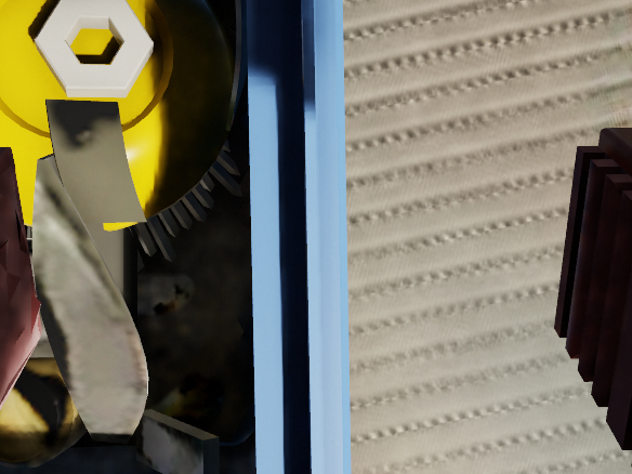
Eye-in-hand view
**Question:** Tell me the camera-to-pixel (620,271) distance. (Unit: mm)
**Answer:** 68

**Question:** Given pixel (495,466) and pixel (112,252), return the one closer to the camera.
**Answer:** pixel (112,252)

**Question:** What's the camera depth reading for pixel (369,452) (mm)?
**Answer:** 266

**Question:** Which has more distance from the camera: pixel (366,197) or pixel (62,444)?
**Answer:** pixel (366,197)

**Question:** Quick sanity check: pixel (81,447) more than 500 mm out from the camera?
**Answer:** Nope.

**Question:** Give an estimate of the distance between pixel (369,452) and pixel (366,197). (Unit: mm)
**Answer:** 82

